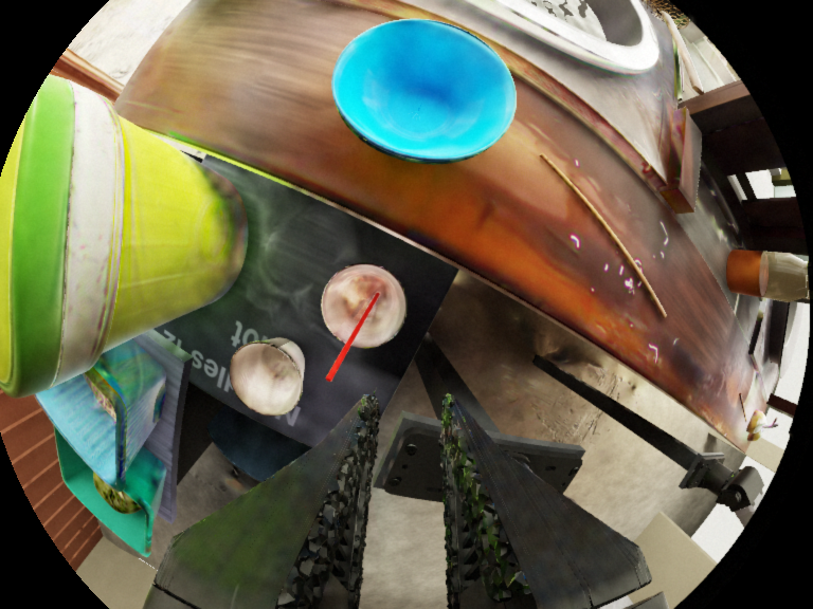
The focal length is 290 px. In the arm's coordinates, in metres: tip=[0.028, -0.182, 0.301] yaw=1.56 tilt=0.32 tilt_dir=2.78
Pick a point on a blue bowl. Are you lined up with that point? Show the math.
Blue bowl: at (448, 98)
Where the gripper would land: (385, 301)
Gap right in the image ≈ 0.038 m
Gap up in the image ≈ 0.183 m
Image right, in the arm's axes = (cos(yaw), sin(yaw)) = (cos(1.56), sin(1.56)) = (0.011, 1.000)
Image up, in the arm's axes = (-sin(yaw), cos(yaw)) = (-1.000, 0.011)
Move = gap right × image right + gap up × image up = 0.038 × (0.011, 1.000) + 0.183 × (-1.000, 0.011) = (-0.183, 0.040) m
Goal = tip + move = (0.028, -0.182) + (-0.183, 0.040) = (-0.155, -0.142) m
Length of the move = √((-0.183)² + 0.040²) = 0.187 m
Lined up (within 0.02 m)? 0.187 ≥ 0.02, so no
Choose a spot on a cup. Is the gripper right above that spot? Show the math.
Cup: at (362, 300)
Where the gripper would land: (385, 301)
Gap right in the image ≈ -0.030 m
Gap up in the image ≈ 0.001 m
Image right, in the arm's axes = (cos(yaw), sin(yaw)) = (cos(1.56), sin(1.56)) = (0.011, 1.000)
Image up, in the arm's axes = (-sin(yaw), cos(yaw)) = (-1.000, 0.011)
Move = gap right × image right + gap up × image up = -0.030 × (0.011, 1.000) + 0.001 × (-1.000, 0.011) = (-0.001, -0.030) m
Goal = tip + move = (0.028, -0.182) + (-0.001, -0.030) = (0.027, -0.212) m
Length of the move = √((-0.001)² + (-0.030)²) = 0.030 m
Lined up (within 0.02 m)? 0.030 ≥ 0.02, so no
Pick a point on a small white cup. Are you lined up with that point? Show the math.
Small white cup: at (277, 384)
Where the gripper would land: (385, 301)
Gap right in the image ≈ -0.149 m
Gap up in the image ≈ -0.116 m
Image right, in the arm's axes = (cos(yaw), sin(yaw)) = (cos(1.56), sin(1.56)) = (0.011, 1.000)
Image up, in the arm's axes = (-sin(yaw), cos(yaw)) = (-1.000, 0.011)
Move = gap right × image right + gap up × image up = -0.149 × (0.011, 1.000) + (-0.116) × (-1.000, 0.011) = (0.114, -0.150) m
Goal = tip + move = (0.028, -0.182) + (0.114, -0.150) = (0.142, -0.332) m
Length of the move = √(0.114² + (-0.150)²) = 0.188 m
Lined up (within 0.02 m)? 0.188 ≥ 0.02, so no
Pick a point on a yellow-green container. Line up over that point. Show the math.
Yellow-green container: at (191, 235)
Where the gripper would land: (385, 301)
Gap right in the image ≈ -0.178 m
Gap up in the image ≈ 0.075 m
Image right, in the arm's axes = (cos(yaw), sin(yaw)) = (cos(1.56), sin(1.56)) = (0.011, 1.000)
Image up, in the arm's axes = (-sin(yaw), cos(yaw)) = (-1.000, 0.011)
Move = gap right × image right + gap up × image up = -0.178 × (0.011, 1.000) + 0.075 × (-1.000, 0.011) = (-0.077, -0.177) m
Goal = tip + move = (0.028, -0.182) + (-0.077, -0.177) = (-0.049, -0.359) m
Length of the move = √((-0.077)² + (-0.177)²) = 0.193 m
Lined up before moving (within 0.02 m)? 0.193 ≥ 0.02, so no
